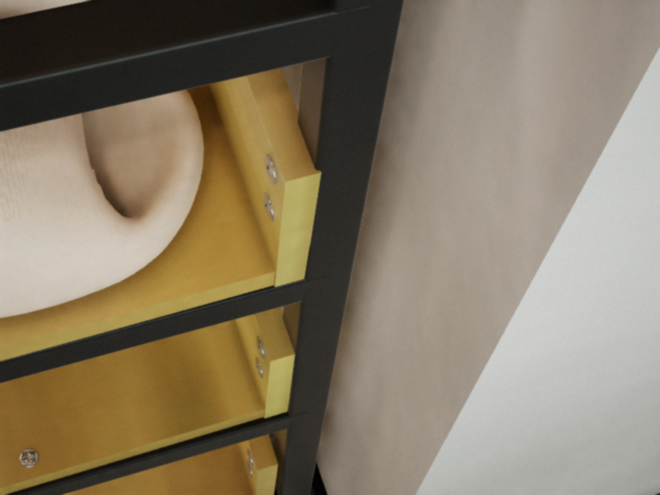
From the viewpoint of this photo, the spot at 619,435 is 642 millimetres away.
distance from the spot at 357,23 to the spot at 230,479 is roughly 545 millimetres
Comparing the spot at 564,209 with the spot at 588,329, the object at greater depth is the spot at 588,329.
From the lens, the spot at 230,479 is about 844 millimetres away.
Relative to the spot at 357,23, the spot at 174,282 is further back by 137 millimetres.
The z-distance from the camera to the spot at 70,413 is 661 millimetres.
